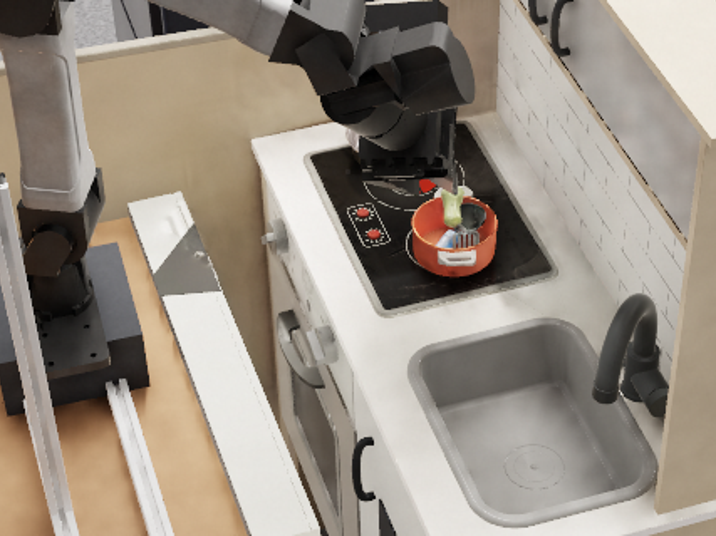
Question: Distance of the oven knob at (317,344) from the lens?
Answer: 1.78 meters.

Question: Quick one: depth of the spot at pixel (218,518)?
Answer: 1.63 meters.

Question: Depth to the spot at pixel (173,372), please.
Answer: 1.78 meters.

